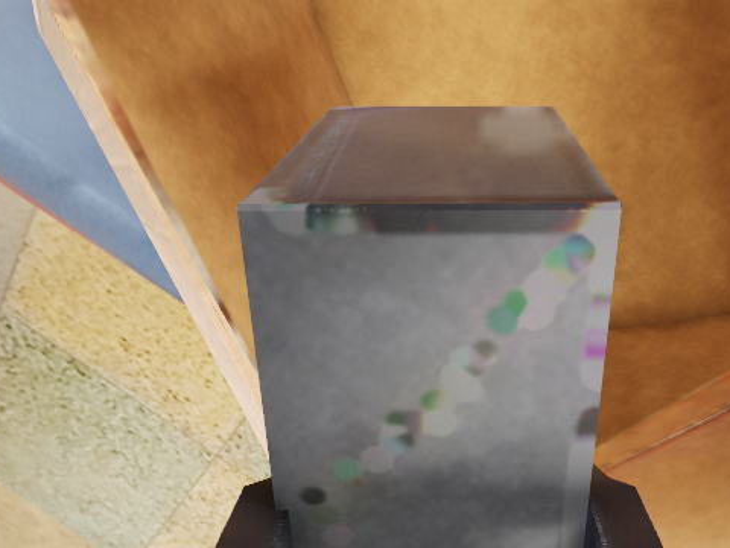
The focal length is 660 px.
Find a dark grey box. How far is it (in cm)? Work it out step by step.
Pixel: (437, 356)
Endpoints: (252, 326), (607, 326)
Span in the image = 607 - 252 = 355 px
Real span ≈ 7.0 cm
Distance = focal length × real span / span in the image = 660 × 7.0 / 355 = 13.0 cm
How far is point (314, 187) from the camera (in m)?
0.128
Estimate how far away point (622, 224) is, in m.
0.550
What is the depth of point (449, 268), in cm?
12.3
